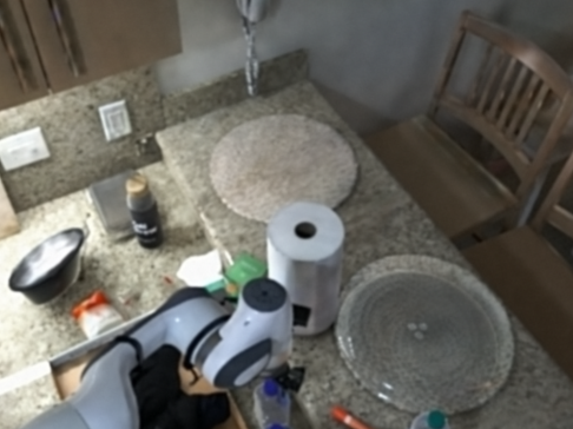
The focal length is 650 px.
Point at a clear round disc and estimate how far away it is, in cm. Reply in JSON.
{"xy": [417, 323], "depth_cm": 137.3}
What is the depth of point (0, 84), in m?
1.165
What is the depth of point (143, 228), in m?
1.633
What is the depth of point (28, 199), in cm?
179.2
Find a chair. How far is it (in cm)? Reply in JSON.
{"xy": [529, 271], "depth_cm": 184.5}
